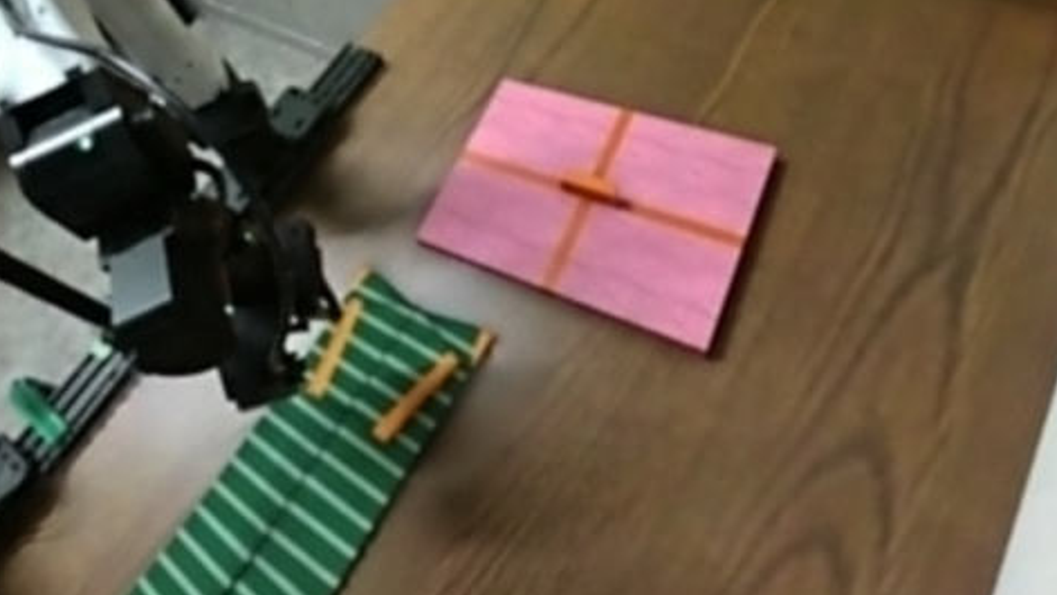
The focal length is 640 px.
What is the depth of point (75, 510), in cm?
65.0
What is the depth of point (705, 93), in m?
0.719
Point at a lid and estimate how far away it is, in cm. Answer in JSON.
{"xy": [645, 261], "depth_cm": 61.9}
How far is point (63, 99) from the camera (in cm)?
35.2
